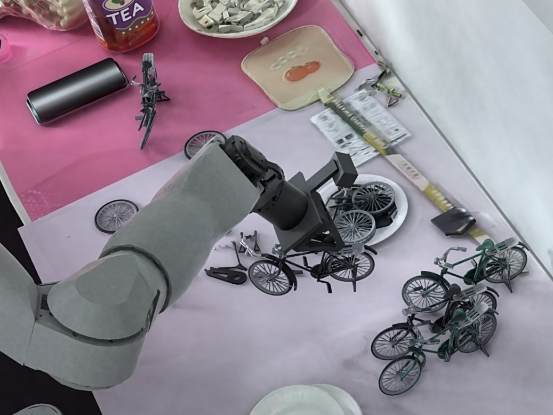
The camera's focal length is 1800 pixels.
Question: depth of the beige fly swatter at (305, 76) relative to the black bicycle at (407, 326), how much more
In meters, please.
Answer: Roughly 0.49 metres farther from the camera.

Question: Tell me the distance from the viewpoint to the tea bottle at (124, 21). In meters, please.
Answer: The depth is 2.94 metres.

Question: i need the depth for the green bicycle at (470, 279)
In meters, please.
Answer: It's about 2.45 metres away.

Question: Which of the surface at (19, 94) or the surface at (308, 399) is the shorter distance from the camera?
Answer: I'd say the surface at (308, 399).

